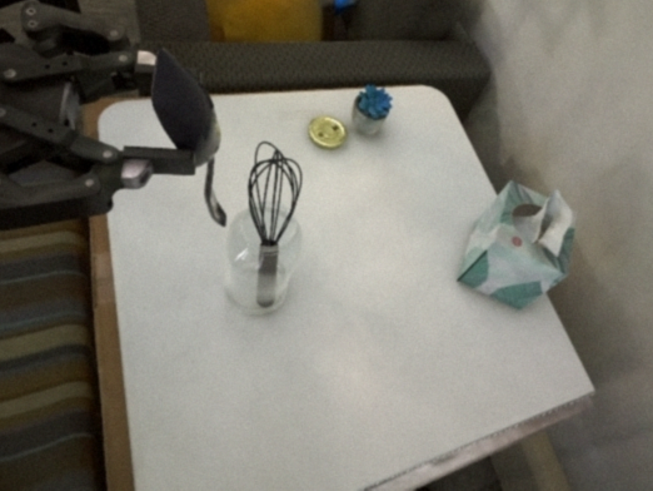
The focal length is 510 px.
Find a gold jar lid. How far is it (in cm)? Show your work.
Position in the image: (337, 132)
Edges: (309, 126), (346, 139)
Apparent span = √((346 − 309)² + (139 − 126)²) = 39 px
True span ≈ 6.4 cm
Depth = focal length × true span ÷ apparent span = 510 × 6.4 ÷ 39 = 83.7 cm
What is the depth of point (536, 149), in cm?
108.7
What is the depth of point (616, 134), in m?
0.897
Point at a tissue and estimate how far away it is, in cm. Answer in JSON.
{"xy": [552, 218], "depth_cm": 71.5}
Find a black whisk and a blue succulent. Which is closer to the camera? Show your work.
Black whisk: at (258, 164), depth ≈ 48.5 cm
Blue succulent: at (368, 120), depth ≈ 83.2 cm
Depths: 48.5 < 83.2
Closer: black whisk
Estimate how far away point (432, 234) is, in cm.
80.5
